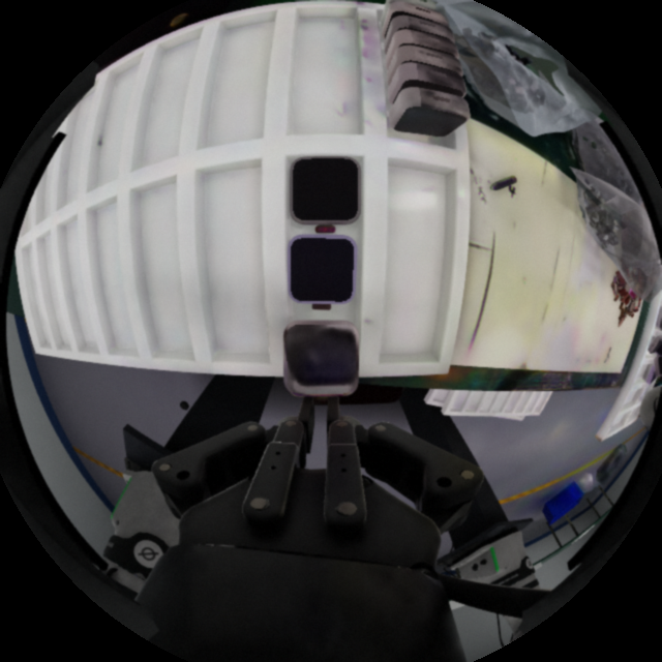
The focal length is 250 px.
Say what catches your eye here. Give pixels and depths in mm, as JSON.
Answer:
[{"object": "rounded rectangular block", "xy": [427, 118], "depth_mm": 109}]

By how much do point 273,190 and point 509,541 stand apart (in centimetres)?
81.2

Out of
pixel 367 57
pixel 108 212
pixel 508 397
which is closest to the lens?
pixel 367 57

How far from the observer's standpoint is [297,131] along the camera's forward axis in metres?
0.14

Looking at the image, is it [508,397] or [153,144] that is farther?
[508,397]

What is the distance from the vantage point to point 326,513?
0.06 meters

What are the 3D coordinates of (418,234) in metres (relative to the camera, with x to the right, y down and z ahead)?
(0.065, -0.072, 0.168)

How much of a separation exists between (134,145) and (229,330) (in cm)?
19.0

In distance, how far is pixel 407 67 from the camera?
8.4 centimetres

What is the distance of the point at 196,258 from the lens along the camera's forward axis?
0.514ft

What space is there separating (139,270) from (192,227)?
7.2cm

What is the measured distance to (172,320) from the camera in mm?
190

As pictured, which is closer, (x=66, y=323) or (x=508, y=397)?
(x=66, y=323)

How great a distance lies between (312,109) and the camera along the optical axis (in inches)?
5.17

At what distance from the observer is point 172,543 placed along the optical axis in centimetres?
16.4

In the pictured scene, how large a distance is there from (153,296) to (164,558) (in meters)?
0.21

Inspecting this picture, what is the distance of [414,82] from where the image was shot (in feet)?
0.30

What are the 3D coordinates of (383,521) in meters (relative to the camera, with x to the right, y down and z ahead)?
(0.016, 0.058, 0.058)
